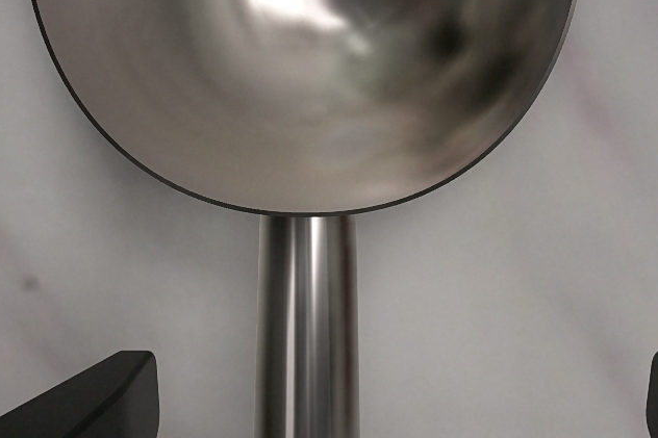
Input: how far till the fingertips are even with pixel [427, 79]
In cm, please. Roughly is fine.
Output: 9 centimeters.
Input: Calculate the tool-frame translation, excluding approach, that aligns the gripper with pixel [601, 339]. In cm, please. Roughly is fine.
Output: Go 6 centimeters to the right and 5 centimeters down.
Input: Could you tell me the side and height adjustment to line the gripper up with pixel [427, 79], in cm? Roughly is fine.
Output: Right by 1 centimeter, up by 2 centimeters.
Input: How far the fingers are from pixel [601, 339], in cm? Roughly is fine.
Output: 13 centimeters.
